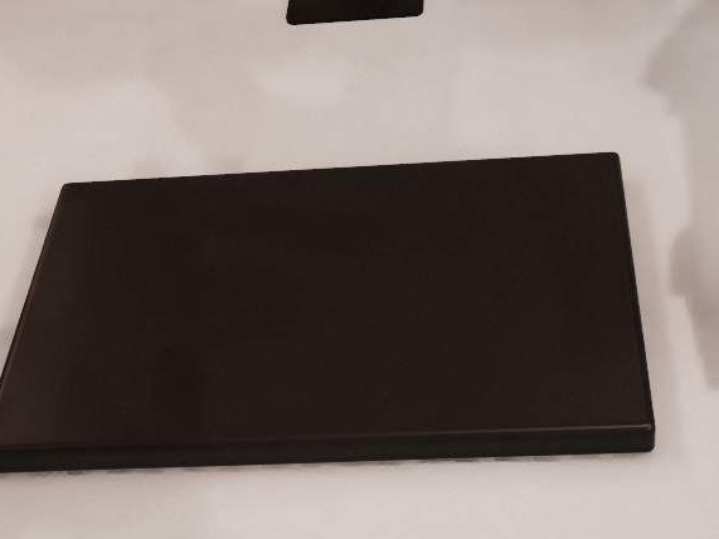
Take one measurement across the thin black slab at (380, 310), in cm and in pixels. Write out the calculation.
Physical size: about 37.7 cm
Endpoints: (17, 324), (638, 301)
Apparent size = sqrt((638 - 17)^2 + (324 - 301)^2) = 621 px
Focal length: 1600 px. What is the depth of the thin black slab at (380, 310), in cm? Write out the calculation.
Depth = focal length * physical size / apparent size = 1600 * 37.7 / 621 = 97.1 cm
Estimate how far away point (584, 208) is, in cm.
101.1
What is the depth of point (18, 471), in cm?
91.5
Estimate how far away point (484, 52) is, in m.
1.210
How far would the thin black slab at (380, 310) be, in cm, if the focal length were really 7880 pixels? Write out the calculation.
Depth = focal length * physical size / apparent size = 7880 * 37.7 / 621 = 478.4 cm
